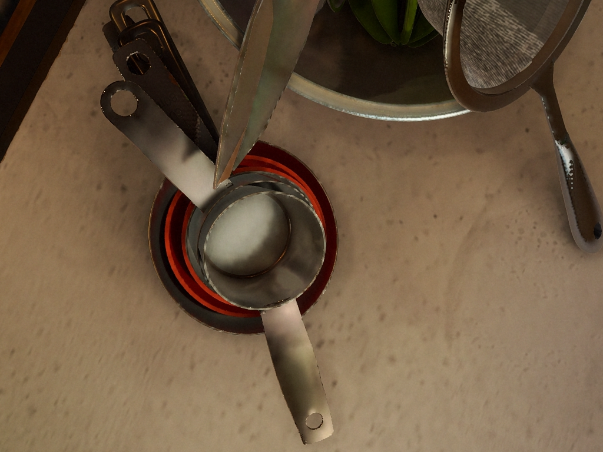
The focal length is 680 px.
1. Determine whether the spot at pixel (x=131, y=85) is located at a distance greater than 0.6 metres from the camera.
No
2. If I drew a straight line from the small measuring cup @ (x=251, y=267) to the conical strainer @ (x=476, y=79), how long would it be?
0.131 metres
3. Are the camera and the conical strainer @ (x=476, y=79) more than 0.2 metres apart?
Yes
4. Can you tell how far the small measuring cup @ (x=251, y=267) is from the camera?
0.321 metres
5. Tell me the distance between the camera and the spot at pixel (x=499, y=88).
0.286 metres
